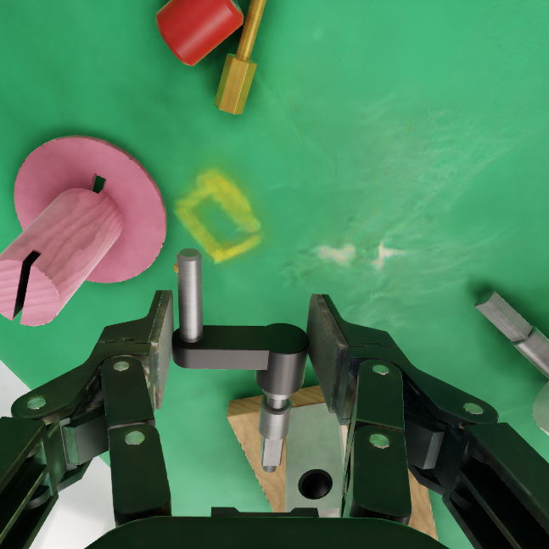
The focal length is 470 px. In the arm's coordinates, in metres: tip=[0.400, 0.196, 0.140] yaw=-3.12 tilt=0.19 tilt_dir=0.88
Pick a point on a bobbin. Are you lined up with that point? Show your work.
Bobbin: at (117, 220)
Going straight down, the gripper lands at: (252, 240)
Offset right in the picture ≈ -0.059 m
Offset up in the picture ≈ 0.010 m
Picture right, in the arm's axes = (cos(yaw), sin(yaw)) = (cos(-3.12), sin(-3.12)) = (-1.000, -0.022)
Picture up, in the arm's axes = (-sin(yaw), cos(yaw)) = (0.022, -1.000)
Move = offset right * picture right + offset up * picture up = -0.059 * (-1.000, -0.022) + 0.010 * (0.022, -1.000) = (0.059, -0.009) m
New position = tip + move = (0.400, 0.196) + (0.059, -0.009) = (0.459, 0.187) m
Distance to move = sqrt(0.059^2 + (-0.009)^2) = 0.060 m
Lined up (within 0.02 m)? 0.060 >= 0.02, so no
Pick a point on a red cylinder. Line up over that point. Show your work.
Red cylinder: at (194, 30)
Going straight down, the gripper lands at: (252, 240)
Offset right in the picture ≈ -0.021 m
Offset up in the picture ≈ 0.083 m
Picture right, in the arm's axes = (cos(yaw), sin(yaw)) = (cos(-3.12), sin(-3.12)) = (-1.000, -0.022)
Picture up, in the arm's axes = (-sin(yaw), cos(yaw)) = (0.022, -1.000)
Move = offset right * picture right + offset up * picture up = -0.021 * (-1.000, -0.022) + 0.083 * (0.022, -1.000) = (0.023, -0.083) m
New position = tip + move = (0.400, 0.196) + (0.023, -0.083) = (0.423, 0.113) m
Distance to move = sqrt(0.023^2 + (-0.083)^2) = 0.086 m
Lined up already (within 0.02 m)? 0.086 >= 0.02, so no
